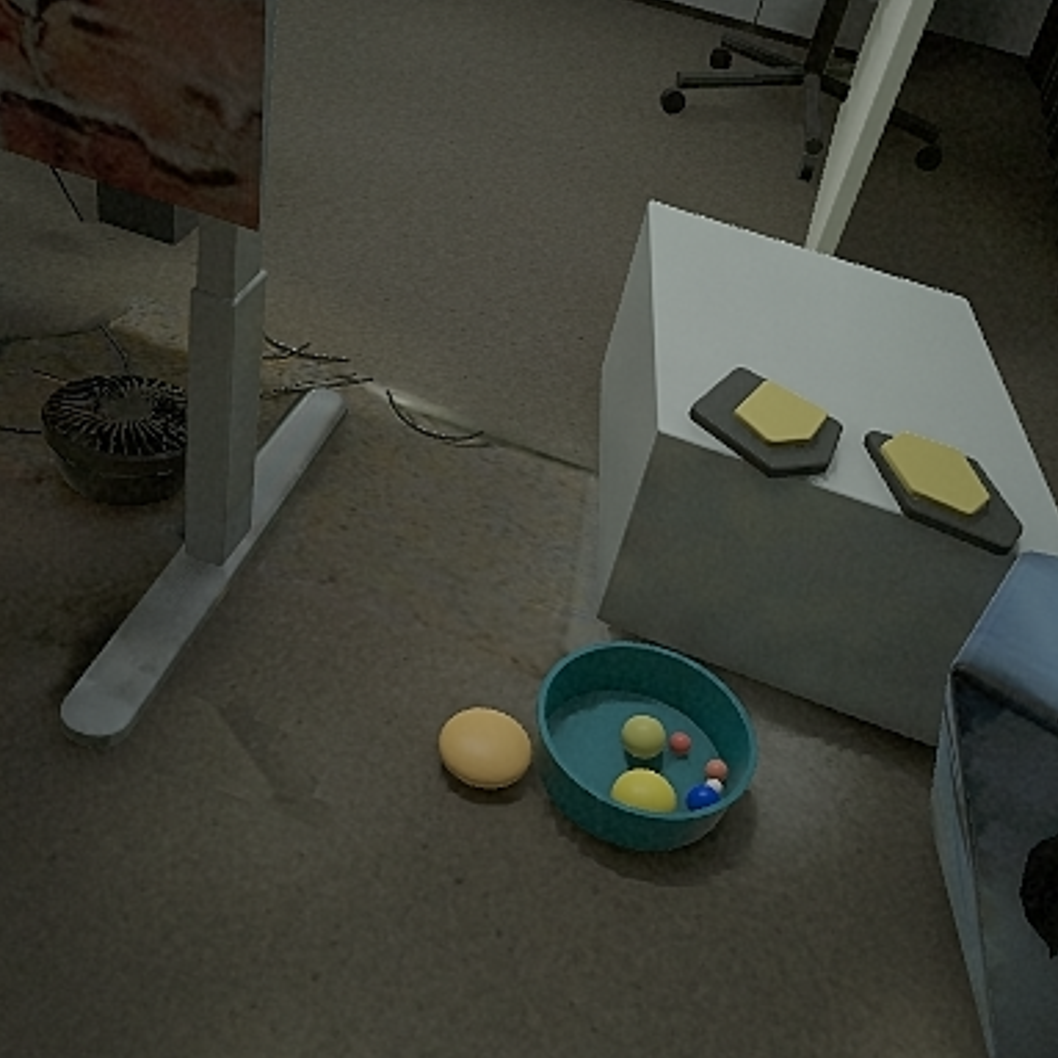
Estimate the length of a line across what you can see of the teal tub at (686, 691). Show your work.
True size ≈ 22.8 cm
Edge pixels: (536, 711), (748, 782)
Size in the image = √((748 - 536)² + (782 - 711)²) = 224 px
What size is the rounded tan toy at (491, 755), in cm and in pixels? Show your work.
True size ≈ 9.5 cm
Edge pixels: (453, 717), (516, 780)
Size in the image = √((516 - 453)² + (780 - 717)²) = 89 px
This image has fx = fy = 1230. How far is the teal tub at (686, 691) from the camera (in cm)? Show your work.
Depth = focal length · true size / size in the image = 1230 · 22.8 / 224 = 125.2 cm
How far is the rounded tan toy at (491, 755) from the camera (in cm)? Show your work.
Depth = focal length · true size / size in the image = 1230 · 9.5 / 89 = 131.3 cm
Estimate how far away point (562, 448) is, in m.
1.75
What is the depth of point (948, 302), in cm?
164.2
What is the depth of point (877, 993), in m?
1.17
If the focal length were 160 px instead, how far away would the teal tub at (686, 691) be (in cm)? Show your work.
Depth = focal length · true size / size in the image = 160 · 22.8 / 224 = 16.3 cm
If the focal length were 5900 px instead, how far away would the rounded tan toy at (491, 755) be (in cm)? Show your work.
Depth = focal length · true size / size in the image = 5900 · 9.5 / 89 = 629.8 cm
